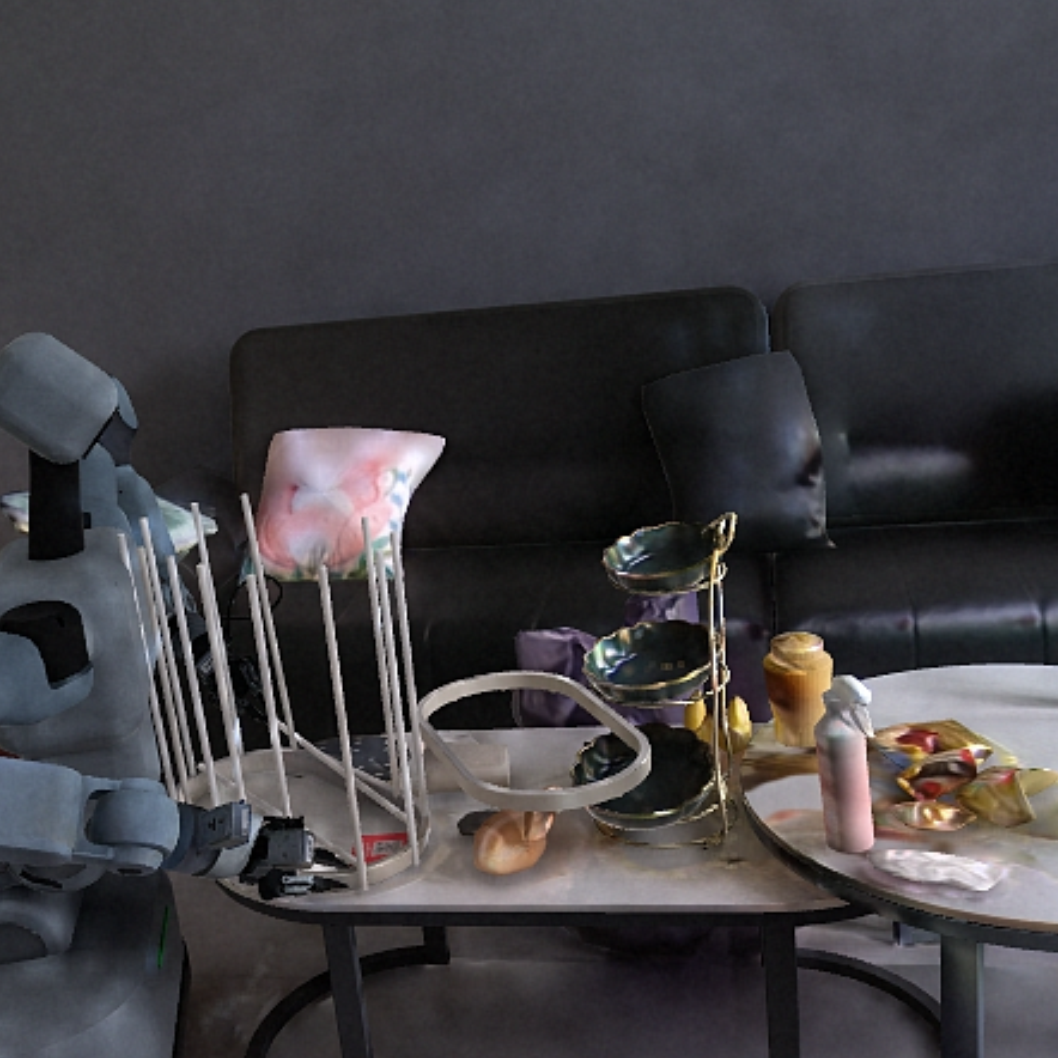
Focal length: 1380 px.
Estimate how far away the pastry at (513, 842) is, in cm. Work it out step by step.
Actual size ≈ 8.8 cm
Edges: (474, 841), (545, 844)
Apparent size = √((545 − 474)² + (844 − 841)²) = 71 px
Distance = focal length × actual size ÷ apparent size = 1380 × 8.8 ÷ 71 = 171.0 cm
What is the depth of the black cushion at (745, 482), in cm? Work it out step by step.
Actual size ≈ 43.5 cm
Edges: (717, 363), (762, 552)
Apparent size = √((762 − 717)² + (552 − 363)²) = 194 px
Distance = focal length × actual size ÷ apparent size = 1380 × 43.5 ÷ 194 = 309.4 cm
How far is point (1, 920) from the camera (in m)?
1.838
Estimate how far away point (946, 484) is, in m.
2.944
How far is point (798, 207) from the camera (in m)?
3.227
